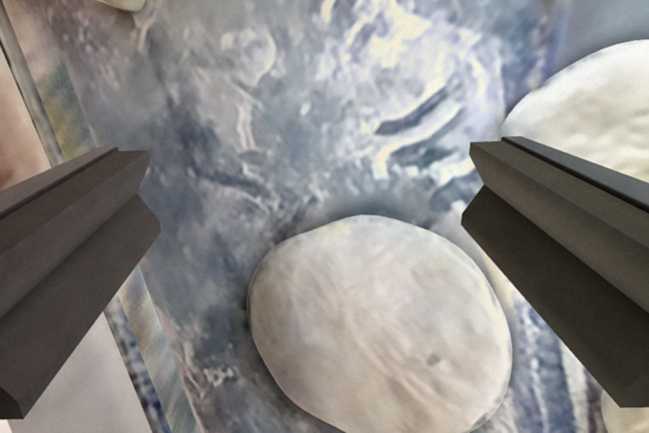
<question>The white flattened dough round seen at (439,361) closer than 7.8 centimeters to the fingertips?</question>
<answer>no</answer>
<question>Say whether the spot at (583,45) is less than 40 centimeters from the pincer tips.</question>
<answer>yes</answer>
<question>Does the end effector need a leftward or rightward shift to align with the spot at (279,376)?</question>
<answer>left</answer>
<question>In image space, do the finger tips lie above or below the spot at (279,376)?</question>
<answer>above</answer>
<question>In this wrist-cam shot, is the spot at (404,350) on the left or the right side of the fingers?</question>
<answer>right</answer>
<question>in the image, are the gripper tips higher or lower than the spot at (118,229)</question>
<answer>higher</answer>
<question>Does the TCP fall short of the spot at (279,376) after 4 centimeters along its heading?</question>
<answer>yes</answer>
